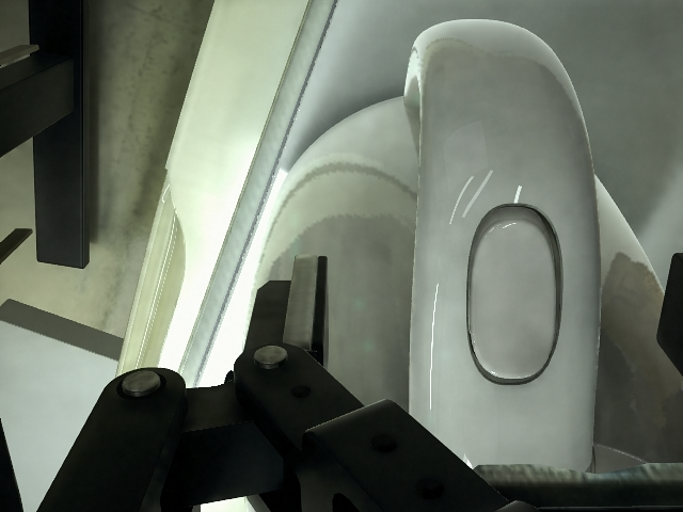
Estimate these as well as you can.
Taken left-right from the claw, the surface at x=190, y=248 is located 4 inches to the left.
The separation between the fingertips and the surface at x=203, y=154 measures 8 inches.
The side of the gripper that the surface at x=340, y=338 is on is the left.
